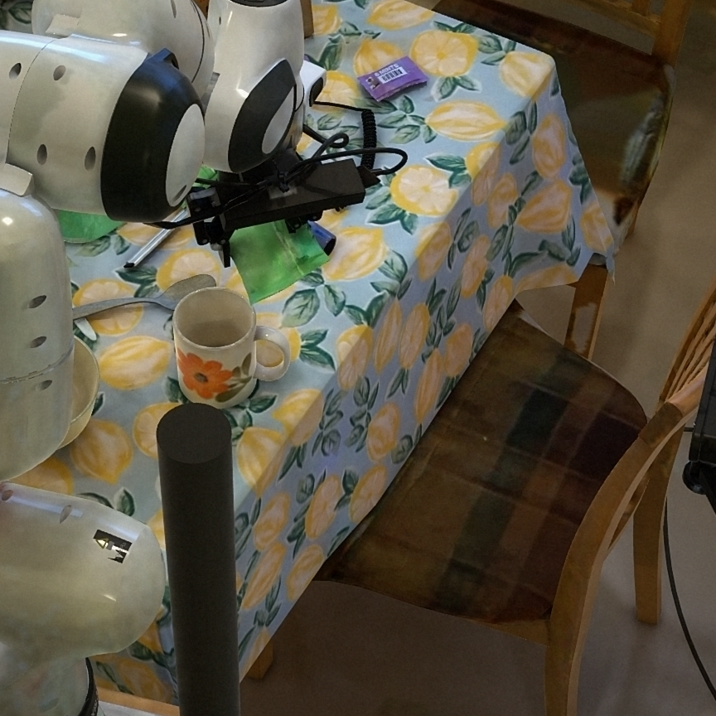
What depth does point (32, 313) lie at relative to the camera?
1.209 metres

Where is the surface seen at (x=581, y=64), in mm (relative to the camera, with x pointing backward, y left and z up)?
(-2718, -319, 420)

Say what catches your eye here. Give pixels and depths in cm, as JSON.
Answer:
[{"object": "metal spoon", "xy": [171, 292], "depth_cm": 204.6}, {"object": "purple packet", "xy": [384, 87], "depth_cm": 224.0}, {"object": "white mug", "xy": [207, 315], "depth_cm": 195.7}]

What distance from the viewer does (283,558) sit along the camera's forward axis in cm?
206.0

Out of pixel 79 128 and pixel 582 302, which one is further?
pixel 582 302

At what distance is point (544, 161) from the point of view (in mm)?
2332

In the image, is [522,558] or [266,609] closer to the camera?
[266,609]

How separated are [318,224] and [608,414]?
0.490 meters

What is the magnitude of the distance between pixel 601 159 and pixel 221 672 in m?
1.761

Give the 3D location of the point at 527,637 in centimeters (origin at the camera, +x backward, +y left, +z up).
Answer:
(-222.9, -20.0, -32.9)

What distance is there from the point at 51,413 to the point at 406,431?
1016 mm

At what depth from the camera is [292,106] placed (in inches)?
65.54

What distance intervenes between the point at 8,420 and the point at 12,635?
18.5 cm

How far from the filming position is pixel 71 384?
1.282 m

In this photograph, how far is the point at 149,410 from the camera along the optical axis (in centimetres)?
195.1

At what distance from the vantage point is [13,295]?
1.196 m

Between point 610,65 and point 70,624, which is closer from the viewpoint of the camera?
point 70,624

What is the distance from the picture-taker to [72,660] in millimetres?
1370
